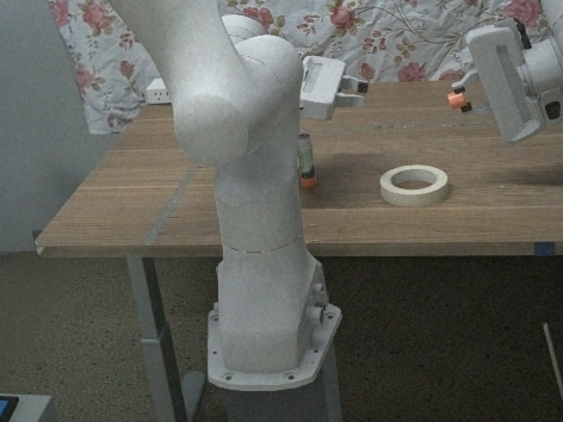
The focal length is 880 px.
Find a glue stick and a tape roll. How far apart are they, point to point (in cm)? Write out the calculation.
Glue stick: pixel (304, 168), depth ≈ 158.5 cm
Tape roll: pixel (433, 194), depth ≈ 147.6 cm
Offset in the image plane ≈ 21.3 cm
Depth offset = 158.5 − 147.6 = 10.9 cm
Straight-line distance = √(offset in the image plane² + depth offset²) = √(21.3² + 10.9²) = 23.9 cm
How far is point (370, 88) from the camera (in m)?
2.02
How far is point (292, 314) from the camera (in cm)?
111.2
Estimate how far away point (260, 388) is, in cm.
109.3
